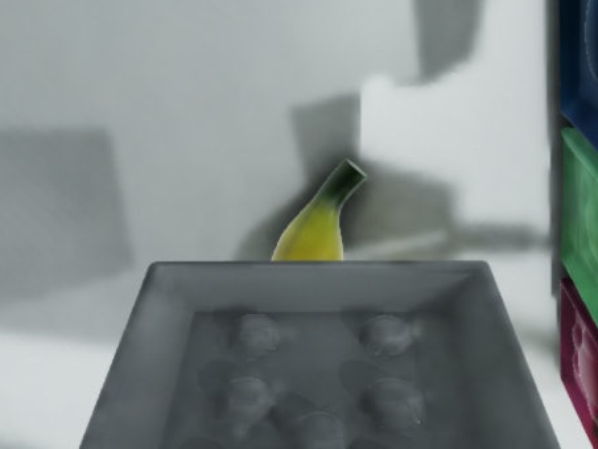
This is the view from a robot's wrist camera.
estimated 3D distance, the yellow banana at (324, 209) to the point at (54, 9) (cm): 10.3
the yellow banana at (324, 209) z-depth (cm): 21.3
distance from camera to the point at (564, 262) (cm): 23.2
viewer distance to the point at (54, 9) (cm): 19.4
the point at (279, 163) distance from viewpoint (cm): 21.8
